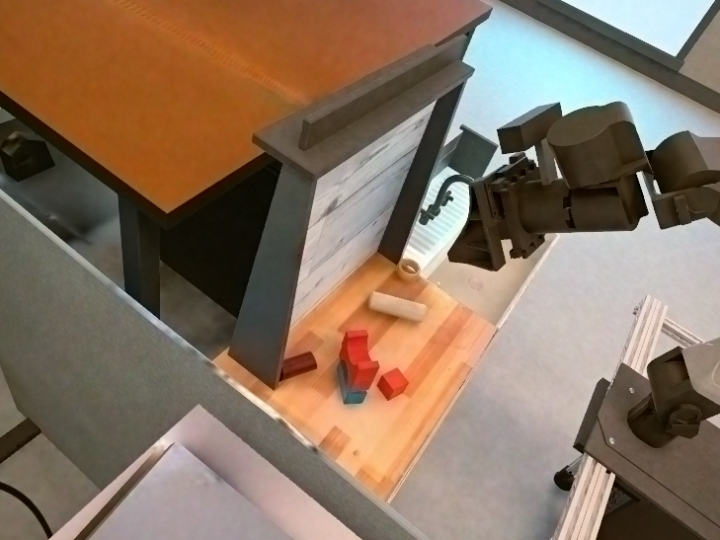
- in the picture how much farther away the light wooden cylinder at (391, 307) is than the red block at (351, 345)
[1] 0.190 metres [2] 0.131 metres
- 2
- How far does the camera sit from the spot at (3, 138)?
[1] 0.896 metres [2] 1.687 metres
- 2
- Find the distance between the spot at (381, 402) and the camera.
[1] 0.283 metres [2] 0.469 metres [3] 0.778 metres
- 3
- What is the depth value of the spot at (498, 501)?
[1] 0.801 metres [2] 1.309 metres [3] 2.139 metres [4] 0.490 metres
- 2
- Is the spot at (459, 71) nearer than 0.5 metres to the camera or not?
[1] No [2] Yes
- 1
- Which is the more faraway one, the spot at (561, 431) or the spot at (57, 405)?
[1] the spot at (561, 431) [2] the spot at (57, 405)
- 1
